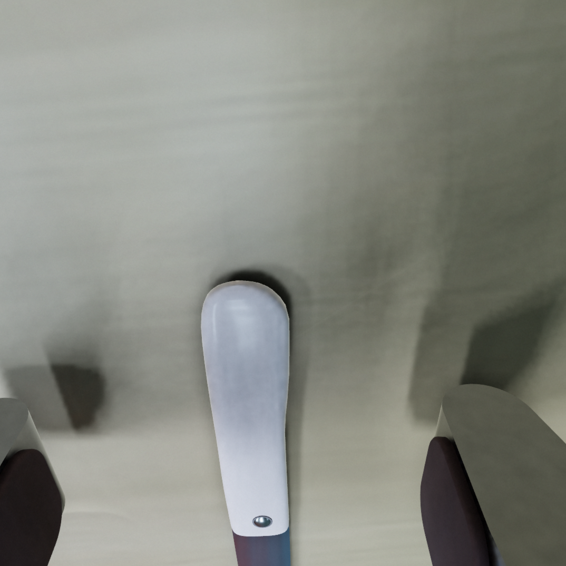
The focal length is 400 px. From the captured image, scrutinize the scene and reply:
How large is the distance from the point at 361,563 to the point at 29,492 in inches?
5.30

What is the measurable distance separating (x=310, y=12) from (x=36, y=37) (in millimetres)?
53

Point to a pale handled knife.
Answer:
(252, 354)

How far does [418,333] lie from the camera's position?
112 mm

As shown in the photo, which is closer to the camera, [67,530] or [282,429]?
[282,429]

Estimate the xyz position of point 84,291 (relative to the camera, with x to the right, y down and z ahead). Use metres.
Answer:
(-0.052, 0.002, 0.103)

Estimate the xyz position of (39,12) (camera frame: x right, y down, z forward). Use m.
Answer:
(-0.046, -0.051, 0.076)

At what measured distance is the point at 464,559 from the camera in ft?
0.246

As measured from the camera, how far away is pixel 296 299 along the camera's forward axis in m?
0.106

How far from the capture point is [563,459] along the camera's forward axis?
8.3cm

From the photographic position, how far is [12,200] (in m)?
0.092

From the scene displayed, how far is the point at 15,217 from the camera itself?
0.308 feet

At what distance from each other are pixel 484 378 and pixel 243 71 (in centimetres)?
10.5

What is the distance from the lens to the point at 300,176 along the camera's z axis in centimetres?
9.1

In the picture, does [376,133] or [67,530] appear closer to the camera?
[376,133]

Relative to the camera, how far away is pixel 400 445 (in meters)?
0.133

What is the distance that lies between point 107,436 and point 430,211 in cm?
11.7
